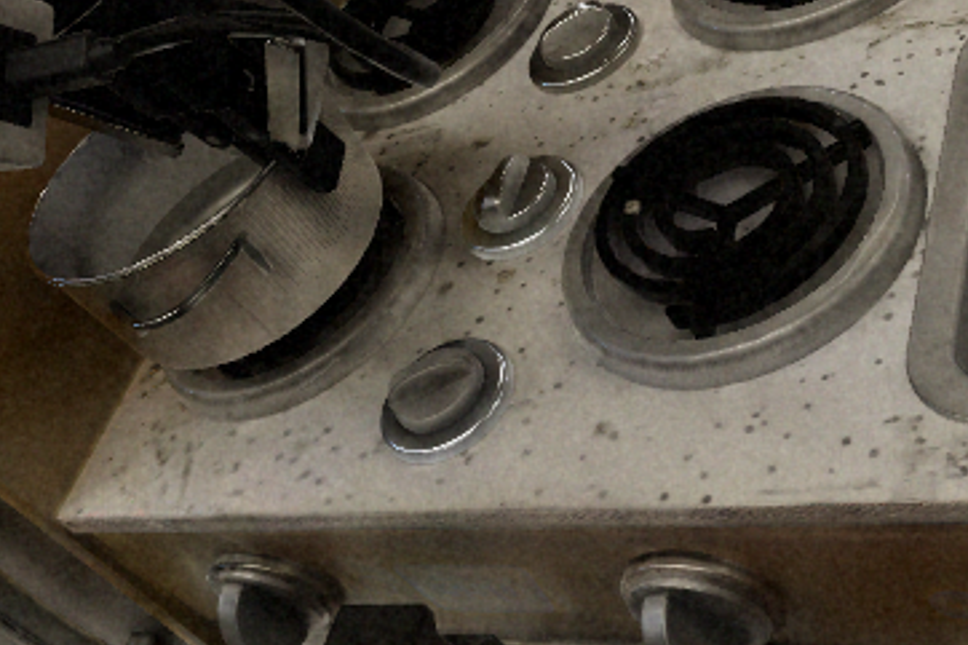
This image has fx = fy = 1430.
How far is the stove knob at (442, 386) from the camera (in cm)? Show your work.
Physical span ≈ 3.5 cm
Endpoints: (396, 414), (479, 364)
Apparent span = √((479 − 396)² + (414 − 364)²) = 97 px
Distance from the camera = focal length × physical span ÷ apparent span = 1430 × 3.5 ÷ 97 = 51.6 cm
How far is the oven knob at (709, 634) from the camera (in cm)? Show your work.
Physical span ≈ 4.3 cm
Endpoints: (642, 634), (770, 634)
Apparent span = 770 − 642 = 128 px
Distance from the camera = focal length × physical span ÷ apparent span = 1430 × 4.3 ÷ 128 = 48.0 cm
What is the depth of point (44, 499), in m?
0.58
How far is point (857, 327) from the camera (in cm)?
45.4
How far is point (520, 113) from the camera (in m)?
0.62
